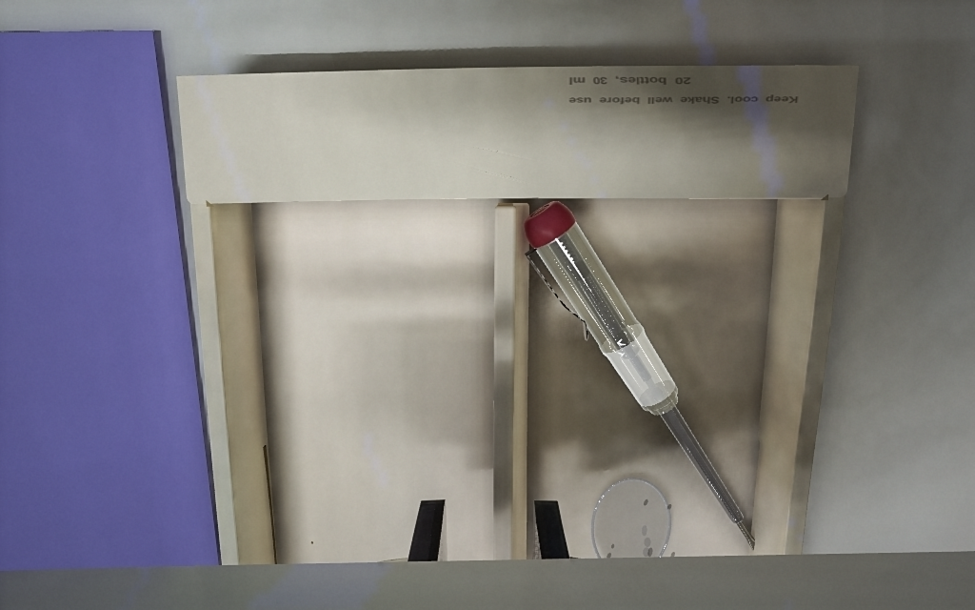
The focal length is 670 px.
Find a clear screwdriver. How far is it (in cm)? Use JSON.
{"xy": [597, 291], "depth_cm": 20.0}
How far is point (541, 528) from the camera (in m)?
0.176
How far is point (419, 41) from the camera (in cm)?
20.3
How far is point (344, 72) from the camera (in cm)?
18.0
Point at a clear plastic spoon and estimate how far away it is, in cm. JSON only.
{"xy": [626, 529], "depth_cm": 23.1}
